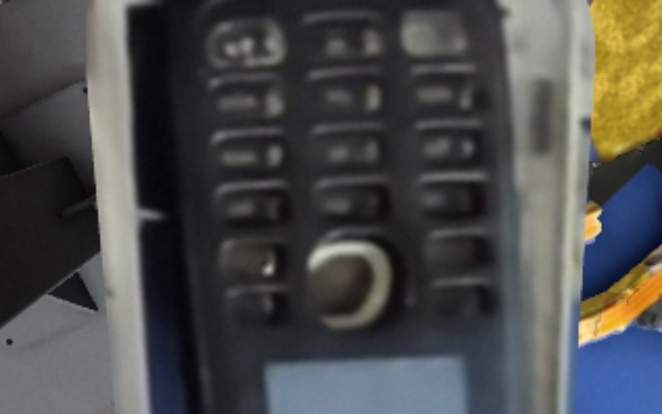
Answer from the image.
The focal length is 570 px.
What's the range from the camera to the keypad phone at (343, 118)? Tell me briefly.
About 74 mm from the camera.
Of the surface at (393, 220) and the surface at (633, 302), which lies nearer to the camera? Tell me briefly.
The surface at (393, 220) is closer.
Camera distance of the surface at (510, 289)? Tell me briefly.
Its depth is about 79 mm.
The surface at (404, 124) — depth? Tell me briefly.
Around 74 mm.
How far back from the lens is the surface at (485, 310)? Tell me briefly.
It's 80 mm away.
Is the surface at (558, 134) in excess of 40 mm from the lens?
Yes
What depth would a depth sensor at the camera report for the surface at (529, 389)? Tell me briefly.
That's 83 mm.
